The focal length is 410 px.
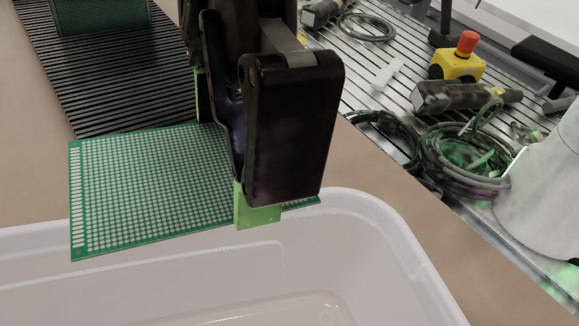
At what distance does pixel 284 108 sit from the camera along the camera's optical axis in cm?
11.9

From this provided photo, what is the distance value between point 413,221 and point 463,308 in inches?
3.53

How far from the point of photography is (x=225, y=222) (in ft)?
0.651

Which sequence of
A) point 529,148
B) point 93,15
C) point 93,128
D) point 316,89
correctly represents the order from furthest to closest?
1. point 529,148
2. point 93,15
3. point 93,128
4. point 316,89

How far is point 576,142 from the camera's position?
0.464 metres

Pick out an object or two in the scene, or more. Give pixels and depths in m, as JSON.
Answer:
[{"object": "green pcb", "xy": [170, 176], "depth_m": 0.216}, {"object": "emergency stop button", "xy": [469, 62], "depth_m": 0.790}, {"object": "coiled cables", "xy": [441, 124], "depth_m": 0.683}]

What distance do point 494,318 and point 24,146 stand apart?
460 millimetres

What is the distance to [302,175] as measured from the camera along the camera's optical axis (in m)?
0.142

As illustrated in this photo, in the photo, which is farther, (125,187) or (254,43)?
(125,187)

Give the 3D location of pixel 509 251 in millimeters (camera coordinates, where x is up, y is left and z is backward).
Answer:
(-118, -295, -545)

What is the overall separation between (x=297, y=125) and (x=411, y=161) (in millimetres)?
533

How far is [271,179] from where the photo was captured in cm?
13.8

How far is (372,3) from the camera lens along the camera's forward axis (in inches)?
43.08

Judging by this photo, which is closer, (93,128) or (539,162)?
(93,128)

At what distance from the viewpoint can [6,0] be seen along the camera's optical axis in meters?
0.621

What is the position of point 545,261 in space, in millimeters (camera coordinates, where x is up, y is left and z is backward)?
(-129, -335, -531)

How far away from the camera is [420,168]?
2.137ft

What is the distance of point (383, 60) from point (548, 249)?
1.658 ft
